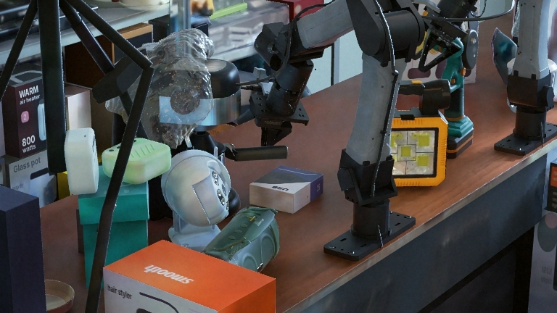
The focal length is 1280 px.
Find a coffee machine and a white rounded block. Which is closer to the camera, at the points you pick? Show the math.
Coffee machine: pixel (265, 151), depth ≈ 230.3 cm
White rounded block: pixel (80, 182), depth ≈ 191.8 cm
Comparison: 191.8 < 230.3
Closer to the camera: white rounded block
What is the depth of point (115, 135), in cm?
225.0
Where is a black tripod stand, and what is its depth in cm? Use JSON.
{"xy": [104, 93], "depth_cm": 197.5}
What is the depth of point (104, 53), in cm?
197.0
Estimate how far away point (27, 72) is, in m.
3.686
